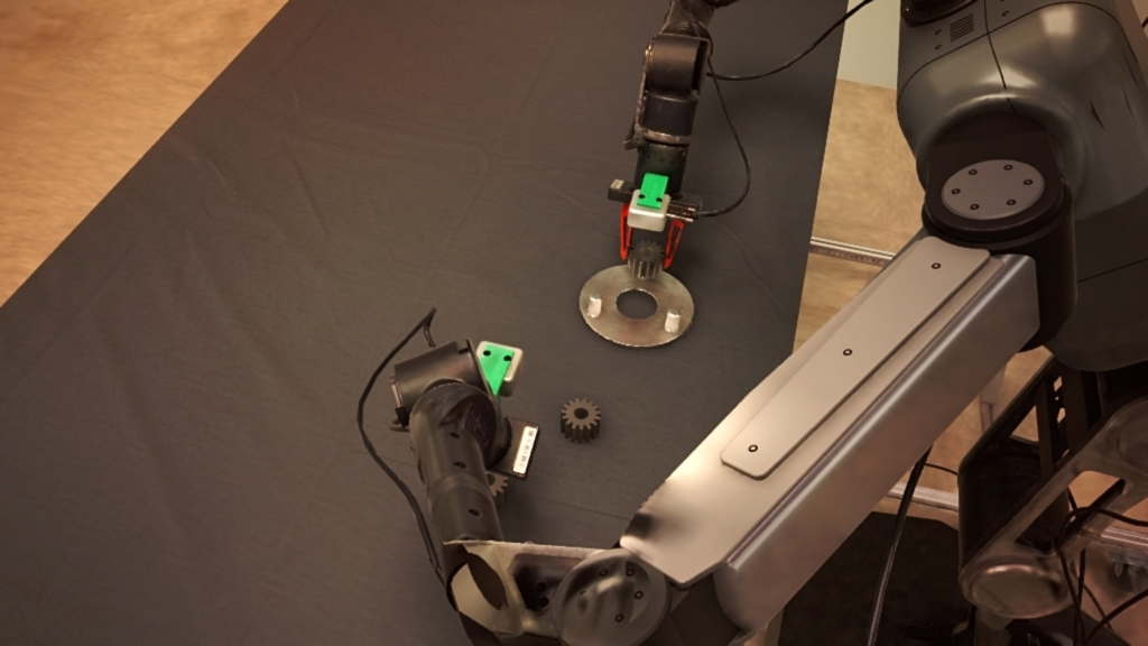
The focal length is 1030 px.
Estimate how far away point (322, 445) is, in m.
1.067
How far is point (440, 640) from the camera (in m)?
0.925
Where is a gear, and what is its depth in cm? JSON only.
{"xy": [584, 425], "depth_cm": 107.4}
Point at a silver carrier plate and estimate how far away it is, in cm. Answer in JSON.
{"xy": [673, 322], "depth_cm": 118.6}
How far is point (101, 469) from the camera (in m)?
1.032
